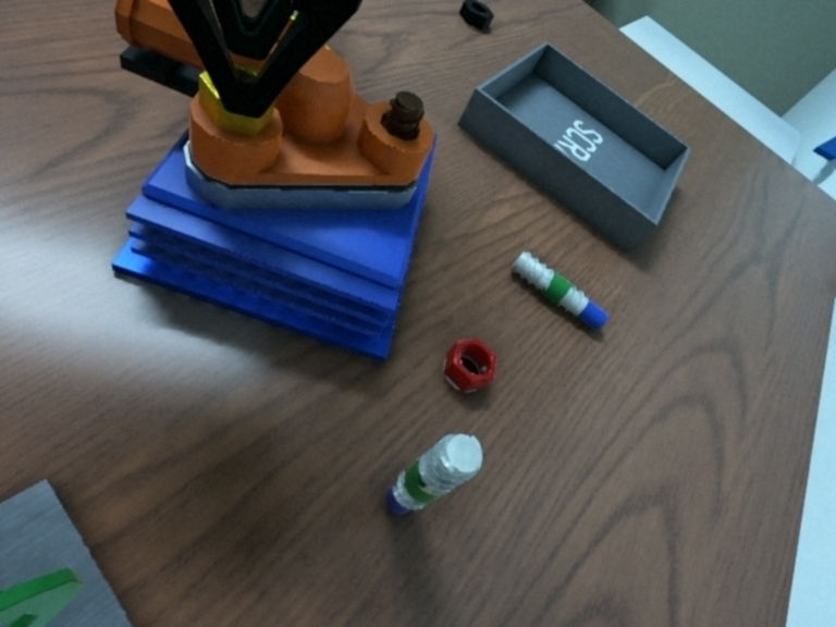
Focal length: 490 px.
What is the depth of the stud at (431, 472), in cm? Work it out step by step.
Actual size ≈ 1.9 cm
Edge pixels: (421, 456), (445, 493)
Apparent size = √((445 - 421)² + (493 - 456)²) = 44 px
Distance = focal length · actual size / apparent size = 490 · 1.9 / 44 = 21.2 cm
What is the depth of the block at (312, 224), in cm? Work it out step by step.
Actual size ≈ 14.7 cm
Edge pixels: (142, 184), (412, 248)
Apparent size = √((412 - 142)² + (248 - 184)²) = 277 px
Distance = focal length · actual size / apparent size = 490 · 14.7 / 277 = 26.0 cm
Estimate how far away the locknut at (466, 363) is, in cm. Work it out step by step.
Actual size ≈ 3.4 cm
Edge pixels: (450, 347), (487, 384)
Apparent size = √((487 - 450)² + (384 - 347)²) = 52 px
Distance = focal length · actual size / apparent size = 490 · 3.4 / 52 = 32.0 cm
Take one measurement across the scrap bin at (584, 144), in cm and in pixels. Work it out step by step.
Actual size ≈ 21.5 cm
Edge pixels: (494, 75), (665, 206)
Apparent size = √((665 - 494)² + (206 - 75)²) = 215 px
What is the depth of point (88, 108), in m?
0.34
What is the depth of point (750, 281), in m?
0.54
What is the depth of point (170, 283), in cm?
28.3
